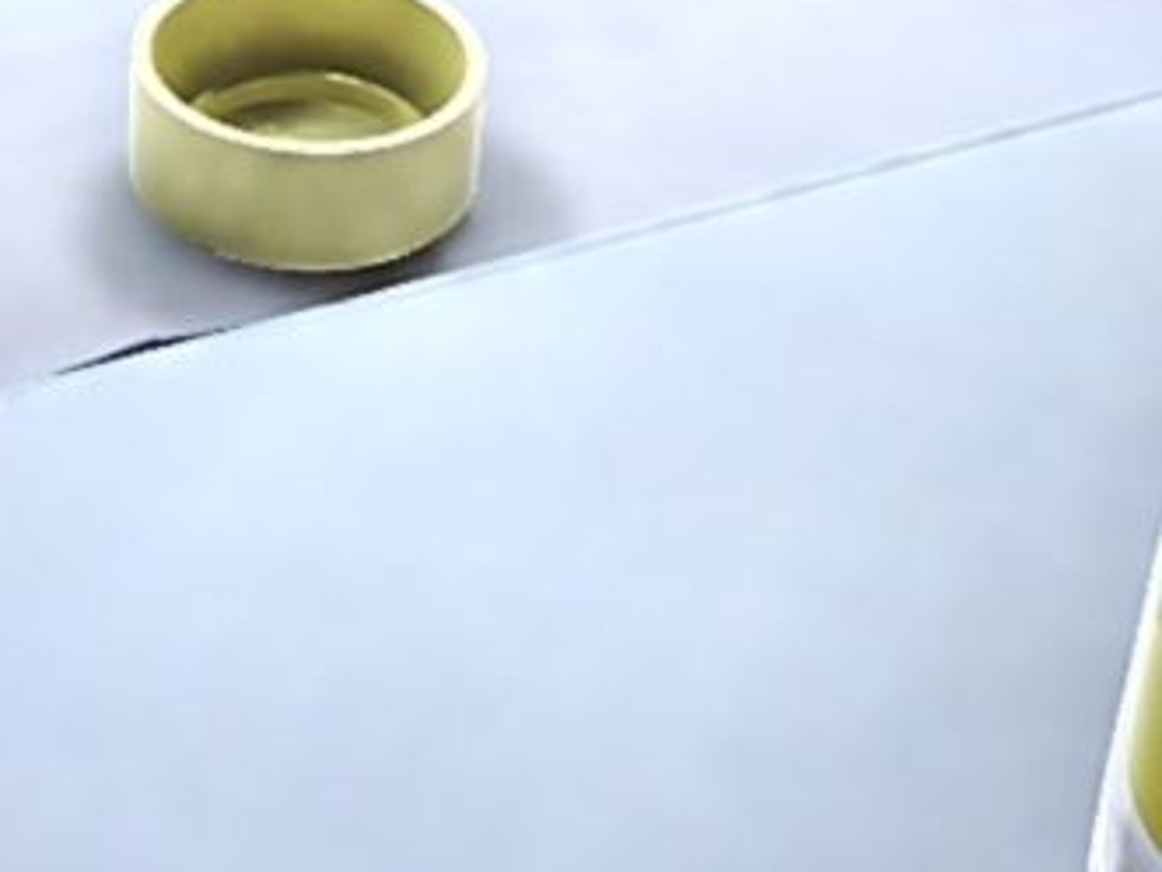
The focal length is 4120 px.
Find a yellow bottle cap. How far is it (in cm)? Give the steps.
Pixel: (292, 71)
Endpoints: (129, 115), (483, 115)
Size in pixels = 483 − 129 = 354 px
Real size ≈ 3.1 cm
Distance from the camera = focal length × real size ÷ size in pixels = 4120 × 3.1 ÷ 354 = 36.1 cm
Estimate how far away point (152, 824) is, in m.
0.222
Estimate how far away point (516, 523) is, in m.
0.246
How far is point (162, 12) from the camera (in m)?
0.365
